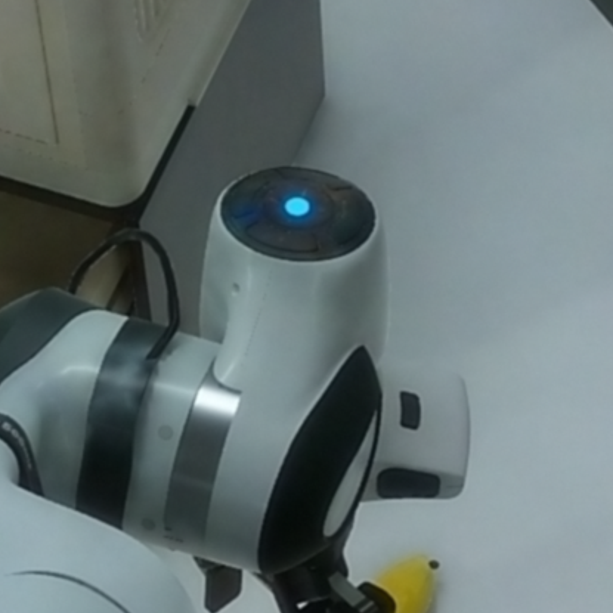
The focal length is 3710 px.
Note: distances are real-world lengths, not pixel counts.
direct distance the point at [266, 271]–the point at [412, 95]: 2 feet
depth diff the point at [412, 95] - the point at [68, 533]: 3 feet
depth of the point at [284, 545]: 5 feet
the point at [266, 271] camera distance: 5 feet
